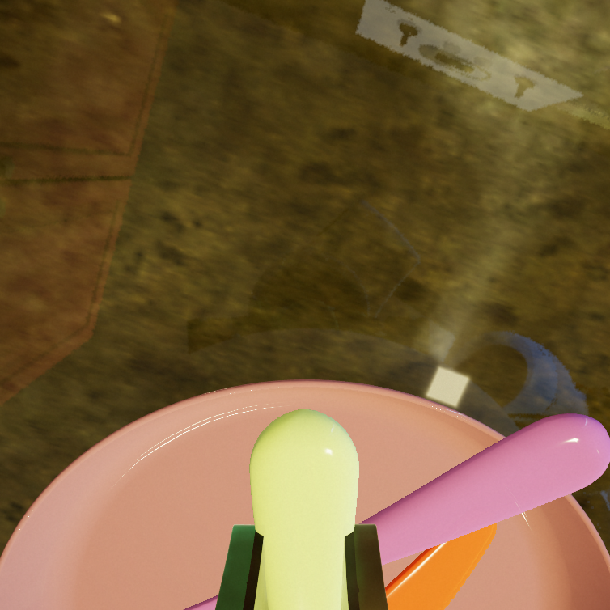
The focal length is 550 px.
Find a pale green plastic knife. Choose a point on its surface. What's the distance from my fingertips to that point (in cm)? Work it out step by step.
Where the fingertips would meet: at (305, 560), depth ≈ 12.3 cm
Pale green plastic knife: at (305, 473), depth ≈ 10.9 cm
Forward = object depth - fingertip depth = 10.9 - 12.3 = -1.4 cm
Right of the fingertips ≈ 0.0 cm
Down from the fingertips ≈ -2.4 cm
Total distance = sqrt(forward^2 + right^2 + down^2) = sqrt((-1.4)^2 + 0.0^2 + (-2.4)^2) = 2.8 cm
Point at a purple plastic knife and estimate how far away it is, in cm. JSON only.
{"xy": [520, 472], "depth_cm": 13.6}
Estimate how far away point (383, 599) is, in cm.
9.9
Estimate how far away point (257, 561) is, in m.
0.11
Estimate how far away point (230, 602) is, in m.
0.10
